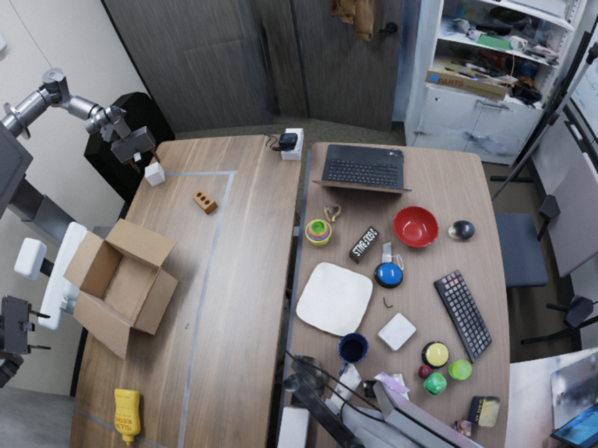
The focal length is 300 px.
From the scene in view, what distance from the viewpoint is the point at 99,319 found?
77.9 cm

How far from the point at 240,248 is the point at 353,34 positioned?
64.02 inches

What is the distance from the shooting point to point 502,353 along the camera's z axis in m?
0.733

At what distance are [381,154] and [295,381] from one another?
920 mm

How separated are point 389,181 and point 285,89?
152.4cm

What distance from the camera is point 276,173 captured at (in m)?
1.133

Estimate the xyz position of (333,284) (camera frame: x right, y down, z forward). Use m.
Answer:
(0.110, 0.192, 0.934)

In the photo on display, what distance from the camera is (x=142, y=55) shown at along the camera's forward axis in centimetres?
193.8

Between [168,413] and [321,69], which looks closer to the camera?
[168,413]

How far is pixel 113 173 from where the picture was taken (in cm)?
189.6

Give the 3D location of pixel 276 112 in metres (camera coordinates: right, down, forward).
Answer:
(-0.191, -0.963, 2.451)

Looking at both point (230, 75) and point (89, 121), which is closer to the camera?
point (89, 121)

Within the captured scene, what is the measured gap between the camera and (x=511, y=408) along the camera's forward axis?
2.366ft

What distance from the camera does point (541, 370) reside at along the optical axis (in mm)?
758

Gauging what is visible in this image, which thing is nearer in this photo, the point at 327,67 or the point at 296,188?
the point at 296,188

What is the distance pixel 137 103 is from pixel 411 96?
2204mm

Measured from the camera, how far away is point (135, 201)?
46.22 inches
